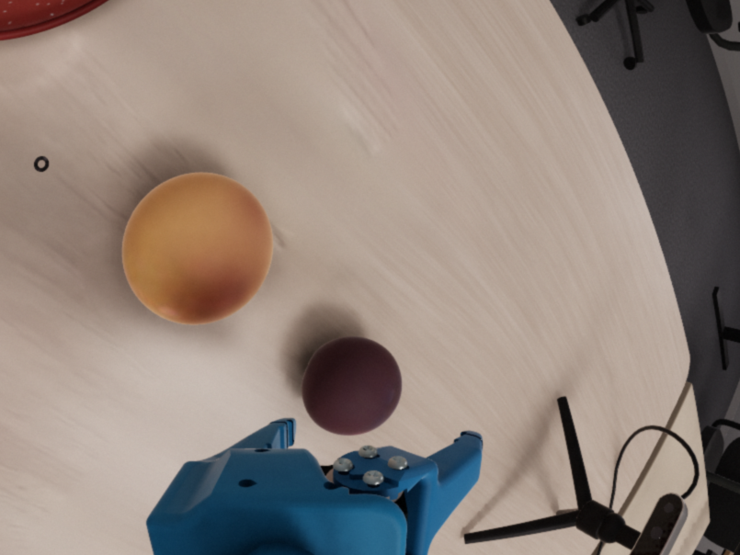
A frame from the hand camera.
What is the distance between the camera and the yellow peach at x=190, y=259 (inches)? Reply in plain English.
The yellow peach at x=190, y=259 sits about 6.4 in away.

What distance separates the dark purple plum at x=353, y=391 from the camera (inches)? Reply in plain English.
It's 8.8 in away.

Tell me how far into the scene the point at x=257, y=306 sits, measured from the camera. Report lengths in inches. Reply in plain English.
Estimated at 9.5 in.

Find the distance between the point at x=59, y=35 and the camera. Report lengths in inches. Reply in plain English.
Its depth is about 6.7 in.

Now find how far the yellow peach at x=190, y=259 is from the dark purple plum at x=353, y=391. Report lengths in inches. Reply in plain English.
~4.0 in

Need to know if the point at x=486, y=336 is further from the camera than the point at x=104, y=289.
Yes

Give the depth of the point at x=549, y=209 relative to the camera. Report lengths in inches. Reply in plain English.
14.0 in or so.

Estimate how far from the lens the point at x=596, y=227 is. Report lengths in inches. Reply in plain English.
Maybe 15.6 in.

